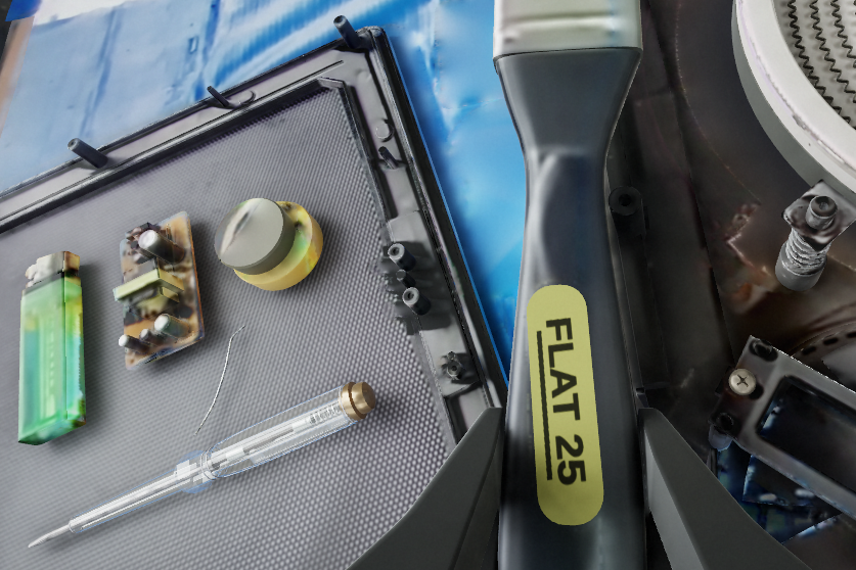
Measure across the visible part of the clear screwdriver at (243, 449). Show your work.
True span ≈ 14.8 cm
Edges: (28, 546), (374, 392)
Apparent span = √((374 - 28)² + (546 - 392)²) = 379 px
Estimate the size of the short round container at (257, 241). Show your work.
True span ≈ 3.1 cm
Edges: (226, 265), (282, 209)
Apparent span = √((282 - 226)² + (265 - 209)²) = 79 px
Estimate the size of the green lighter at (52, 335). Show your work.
True span ≈ 8.4 cm
Edges: (52, 254), (52, 440)
Apparent span = 440 - 254 = 186 px
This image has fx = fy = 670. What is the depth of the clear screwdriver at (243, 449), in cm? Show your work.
Depth = focal length · true span / apparent span = 670 · 14.8 / 379 = 26.2 cm
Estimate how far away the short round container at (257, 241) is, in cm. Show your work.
Depth = focal length · true span / apparent span = 670 · 3.1 / 79 = 26.3 cm
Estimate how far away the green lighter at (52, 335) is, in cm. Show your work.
Depth = focal length · true span / apparent span = 670 · 8.4 / 186 = 30.3 cm
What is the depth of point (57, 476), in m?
0.27
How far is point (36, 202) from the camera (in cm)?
34.0
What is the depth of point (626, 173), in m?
0.26
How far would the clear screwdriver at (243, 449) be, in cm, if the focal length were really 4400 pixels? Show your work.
Depth = focal length · true span / apparent span = 4400 · 14.8 / 379 = 171.8 cm
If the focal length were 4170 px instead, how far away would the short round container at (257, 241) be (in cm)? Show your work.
Depth = focal length · true span / apparent span = 4170 · 3.1 / 79 = 163.6 cm
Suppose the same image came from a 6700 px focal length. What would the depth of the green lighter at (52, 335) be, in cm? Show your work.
Depth = focal length · true span / apparent span = 6700 · 8.4 / 186 = 302.6 cm
